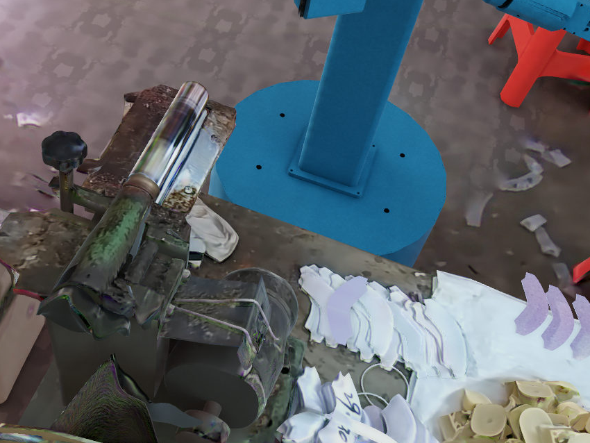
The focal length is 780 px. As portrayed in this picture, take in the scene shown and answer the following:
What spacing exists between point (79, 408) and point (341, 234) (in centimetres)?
100.9

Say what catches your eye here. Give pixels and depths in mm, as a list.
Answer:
- red plastic stool (538,44): 2350 mm
- machine hand knob (57,149): 768 mm

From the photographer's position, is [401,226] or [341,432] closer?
[341,432]

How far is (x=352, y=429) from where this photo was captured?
0.889 meters

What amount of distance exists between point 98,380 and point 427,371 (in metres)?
0.469

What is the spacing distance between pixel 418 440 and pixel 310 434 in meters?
0.138

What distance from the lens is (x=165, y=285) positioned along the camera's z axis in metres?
0.799

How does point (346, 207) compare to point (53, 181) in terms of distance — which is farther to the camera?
point (346, 207)

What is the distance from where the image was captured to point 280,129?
187.3 cm

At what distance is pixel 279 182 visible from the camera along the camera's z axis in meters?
1.770

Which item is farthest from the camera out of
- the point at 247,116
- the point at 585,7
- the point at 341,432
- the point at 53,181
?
the point at 247,116

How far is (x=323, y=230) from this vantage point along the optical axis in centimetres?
170.7

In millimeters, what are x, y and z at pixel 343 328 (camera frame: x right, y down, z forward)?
(65, 146, 1060)

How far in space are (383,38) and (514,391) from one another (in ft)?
2.373

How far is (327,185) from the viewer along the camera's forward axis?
177.5 cm

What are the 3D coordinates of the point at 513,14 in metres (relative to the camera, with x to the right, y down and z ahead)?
(0.314, -0.297, 1.125)

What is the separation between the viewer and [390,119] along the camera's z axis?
6.432 ft

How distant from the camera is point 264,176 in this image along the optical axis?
1.772 meters
